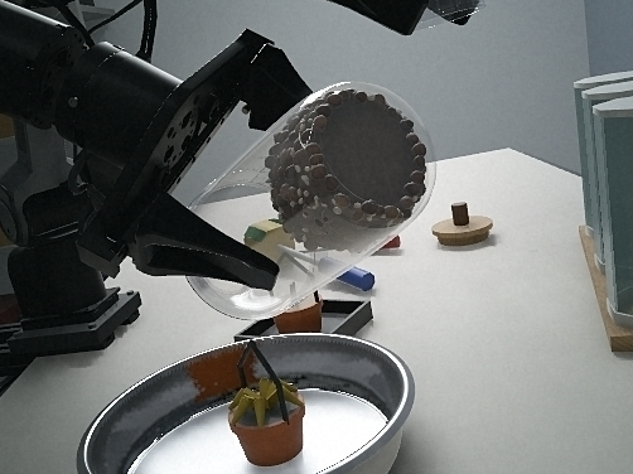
Prompt: How much more remote from the camera is the yellow plant at column 264, row 416 than the point at column 18, row 11?
Response: 0.121 m

Prompt: How much more remote from the camera is the wooden lid at column 474, row 230 than the point at column 67, row 473?
Response: 0.360 m

Prompt: How much more remote from the camera is the point at column 40, row 135 than the point at column 447, row 387?
Response: 0.173 m

